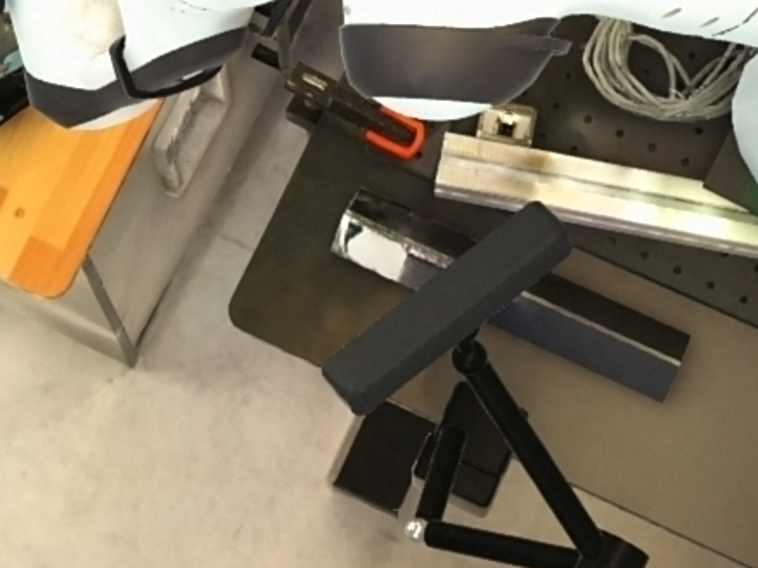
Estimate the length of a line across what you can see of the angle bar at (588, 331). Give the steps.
Physical size ~ 5.3 cm
Edge pixels: (574, 363), (604, 296)
Size in the image = sqrt((604 - 574)**2 + (363 - 296)**2) = 73 px
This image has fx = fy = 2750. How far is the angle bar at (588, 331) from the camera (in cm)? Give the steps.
Depth = focal length * physical size / size in the image = 2750 * 5.3 / 73 = 199.7 cm
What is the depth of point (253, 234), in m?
2.757
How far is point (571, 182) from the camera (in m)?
1.975
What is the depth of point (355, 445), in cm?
263.7
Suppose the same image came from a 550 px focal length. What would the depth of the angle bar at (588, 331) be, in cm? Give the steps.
Depth = focal length * physical size / size in the image = 550 * 5.3 / 73 = 39.9 cm
